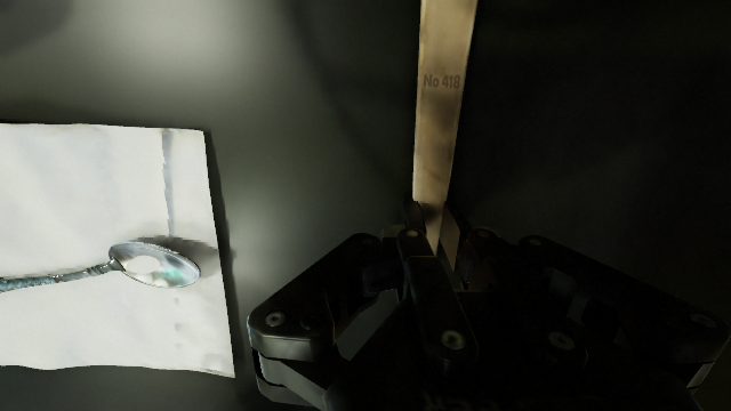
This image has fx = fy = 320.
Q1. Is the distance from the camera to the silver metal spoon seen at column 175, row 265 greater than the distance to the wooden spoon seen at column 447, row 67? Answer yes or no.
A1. yes

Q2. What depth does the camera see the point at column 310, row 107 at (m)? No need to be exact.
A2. roughly 0.15 m

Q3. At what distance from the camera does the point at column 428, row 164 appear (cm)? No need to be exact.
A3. roughly 16 cm

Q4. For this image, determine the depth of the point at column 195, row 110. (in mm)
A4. roughly 151 mm

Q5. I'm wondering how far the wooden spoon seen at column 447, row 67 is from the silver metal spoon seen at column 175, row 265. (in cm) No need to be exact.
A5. roughly 17 cm

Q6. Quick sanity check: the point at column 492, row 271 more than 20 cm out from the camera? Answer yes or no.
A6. no

